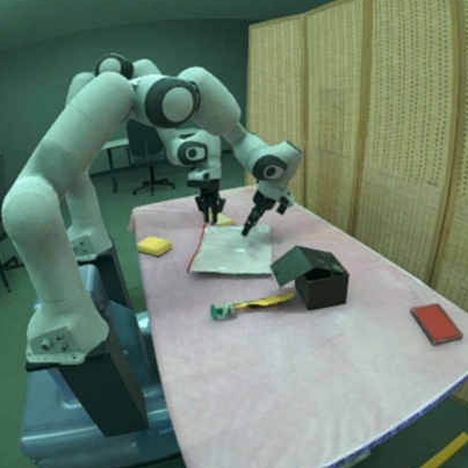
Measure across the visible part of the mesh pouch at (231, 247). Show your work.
True size ≈ 24.4 cm
Opposite edges: (197, 247), (271, 249)
Size in pixels = √((271 − 197)² + (249 − 247)²) = 74 px
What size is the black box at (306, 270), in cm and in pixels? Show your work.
True size ≈ 17.5 cm
Opposite edges: (289, 250), (335, 305)
Size in pixels = √((335 − 289)² + (305 − 250)²) = 72 px
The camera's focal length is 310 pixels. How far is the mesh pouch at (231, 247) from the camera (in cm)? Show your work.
Distance = focal length × true size ÷ size in pixels = 310 × 24.4 ÷ 74 = 102.2 cm
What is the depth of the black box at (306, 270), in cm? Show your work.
Distance = focal length × true size ÷ size in pixels = 310 × 17.5 ÷ 72 = 75.3 cm
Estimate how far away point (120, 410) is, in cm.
68.6
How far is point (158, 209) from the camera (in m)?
1.407
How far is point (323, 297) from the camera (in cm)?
70.7
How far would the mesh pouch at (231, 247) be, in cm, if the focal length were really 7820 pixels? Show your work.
Distance = focal length × true size ÷ size in pixels = 7820 × 24.4 ÷ 74 = 2578.5 cm
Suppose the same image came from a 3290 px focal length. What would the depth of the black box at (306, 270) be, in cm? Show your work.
Distance = focal length × true size ÷ size in pixels = 3290 × 17.5 ÷ 72 = 799.7 cm
